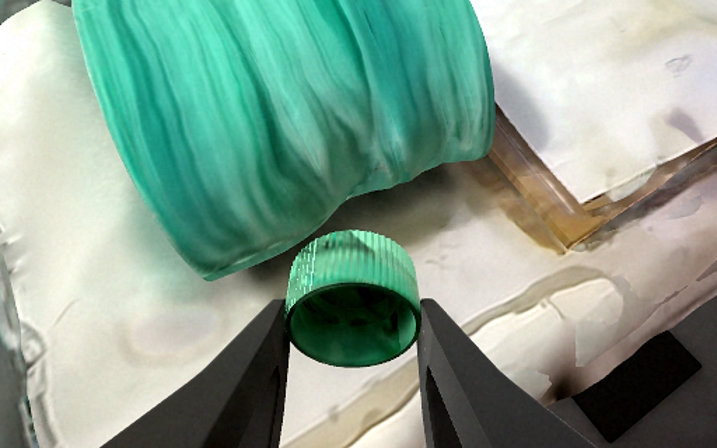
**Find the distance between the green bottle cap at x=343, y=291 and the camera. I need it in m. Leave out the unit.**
0.114

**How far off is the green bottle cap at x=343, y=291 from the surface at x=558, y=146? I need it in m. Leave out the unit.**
0.118

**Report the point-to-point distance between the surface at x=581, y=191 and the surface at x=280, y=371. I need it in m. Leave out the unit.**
0.135

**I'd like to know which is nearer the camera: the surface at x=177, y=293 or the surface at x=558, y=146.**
surface at x=177, y=293

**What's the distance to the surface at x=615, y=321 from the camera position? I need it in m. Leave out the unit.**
0.165

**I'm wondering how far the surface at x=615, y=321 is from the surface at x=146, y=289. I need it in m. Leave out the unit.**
0.171

